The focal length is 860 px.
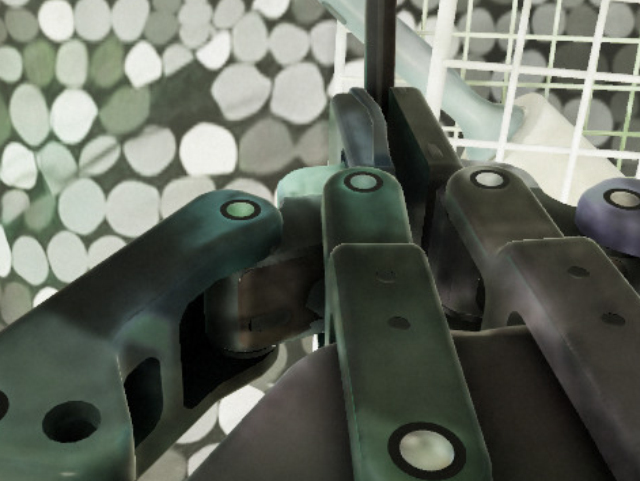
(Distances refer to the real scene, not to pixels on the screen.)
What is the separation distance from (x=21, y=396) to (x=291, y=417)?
28 mm

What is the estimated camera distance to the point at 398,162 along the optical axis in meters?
0.157

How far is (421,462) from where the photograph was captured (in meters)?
0.074

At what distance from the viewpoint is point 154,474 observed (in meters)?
0.728

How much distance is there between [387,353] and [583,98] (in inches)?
9.66

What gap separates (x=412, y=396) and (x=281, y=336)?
4.7cm

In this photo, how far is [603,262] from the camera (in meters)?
0.103

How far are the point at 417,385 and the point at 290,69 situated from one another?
22.35 inches

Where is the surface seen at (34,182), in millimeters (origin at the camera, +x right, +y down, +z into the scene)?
(-237, -48, 697)

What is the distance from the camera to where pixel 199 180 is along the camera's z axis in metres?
0.651

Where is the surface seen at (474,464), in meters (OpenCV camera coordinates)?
(0.013, 0.019, 0.075)

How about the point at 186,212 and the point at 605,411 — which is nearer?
the point at 605,411

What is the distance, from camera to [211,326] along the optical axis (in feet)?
0.412

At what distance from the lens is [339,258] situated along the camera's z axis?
0.103 metres

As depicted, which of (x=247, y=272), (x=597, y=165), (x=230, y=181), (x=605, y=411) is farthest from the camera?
(x=230, y=181)

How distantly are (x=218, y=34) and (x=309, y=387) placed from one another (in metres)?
0.562

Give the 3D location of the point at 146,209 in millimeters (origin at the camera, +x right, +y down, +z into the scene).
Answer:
(-135, -24, 658)

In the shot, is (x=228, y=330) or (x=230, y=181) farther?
(x=230, y=181)

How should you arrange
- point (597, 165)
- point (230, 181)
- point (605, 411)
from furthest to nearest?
point (230, 181), point (597, 165), point (605, 411)

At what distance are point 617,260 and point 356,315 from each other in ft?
0.162

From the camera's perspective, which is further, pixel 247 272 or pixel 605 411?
pixel 247 272

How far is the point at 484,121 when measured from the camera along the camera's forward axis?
467mm

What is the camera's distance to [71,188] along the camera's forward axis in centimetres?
66.4
